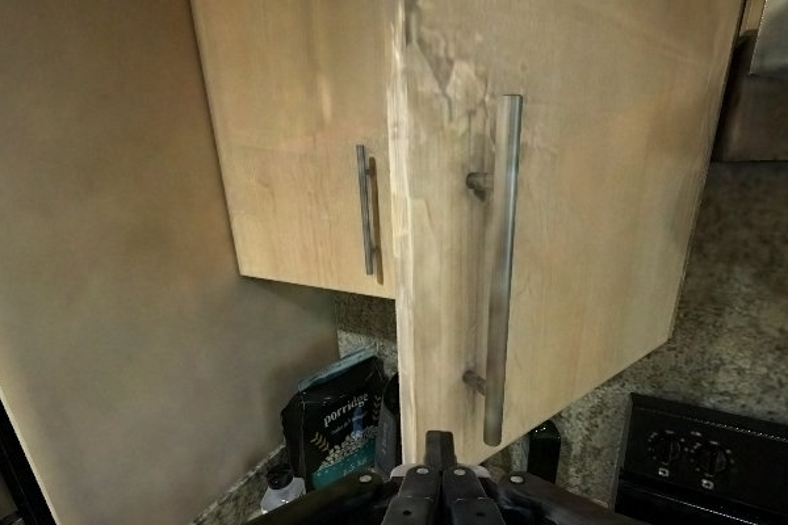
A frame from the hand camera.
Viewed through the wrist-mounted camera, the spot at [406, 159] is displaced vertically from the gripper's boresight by 14.1 centimeters up.
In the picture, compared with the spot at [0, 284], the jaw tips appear lower.
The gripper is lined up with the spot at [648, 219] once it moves 21.0 centimeters right and 14.9 centimeters up.
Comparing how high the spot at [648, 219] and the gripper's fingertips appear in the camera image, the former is higher.
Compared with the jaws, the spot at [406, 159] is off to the left.
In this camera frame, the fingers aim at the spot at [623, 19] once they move up.
